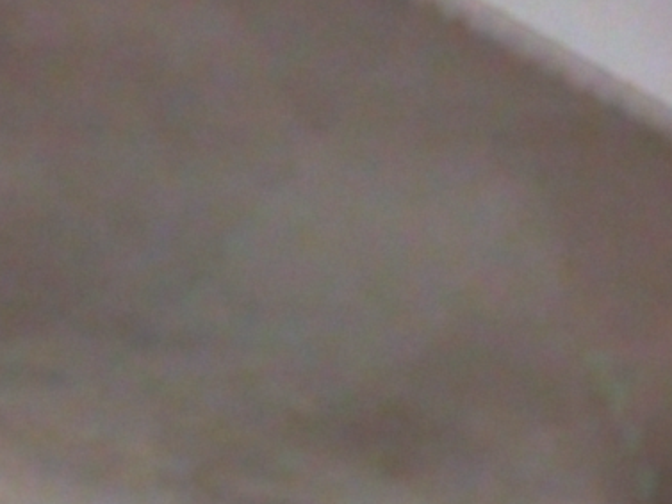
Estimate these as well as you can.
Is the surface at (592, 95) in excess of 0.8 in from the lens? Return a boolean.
true

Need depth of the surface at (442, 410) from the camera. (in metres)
about 0.069 m

